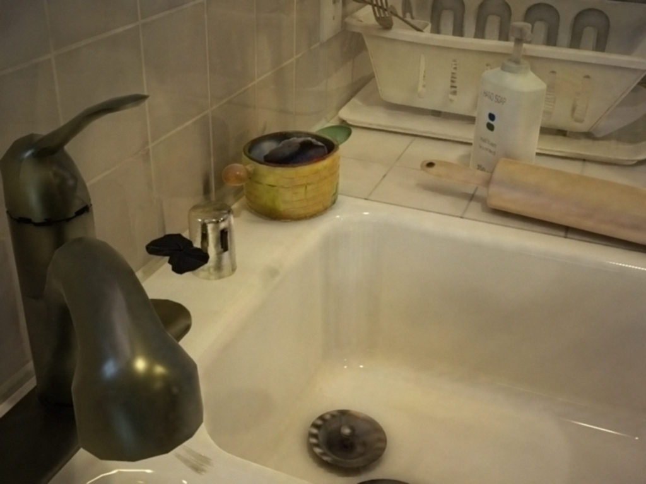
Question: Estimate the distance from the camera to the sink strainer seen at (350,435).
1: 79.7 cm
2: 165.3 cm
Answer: 1: 79.7 cm

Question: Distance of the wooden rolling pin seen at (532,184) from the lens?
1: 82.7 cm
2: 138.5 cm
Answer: 1: 82.7 cm

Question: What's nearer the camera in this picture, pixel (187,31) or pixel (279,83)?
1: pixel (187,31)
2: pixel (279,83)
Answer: 1: pixel (187,31)

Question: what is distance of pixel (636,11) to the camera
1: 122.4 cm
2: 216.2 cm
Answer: 1: 122.4 cm

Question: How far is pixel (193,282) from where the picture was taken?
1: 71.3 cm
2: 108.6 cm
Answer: 1: 71.3 cm

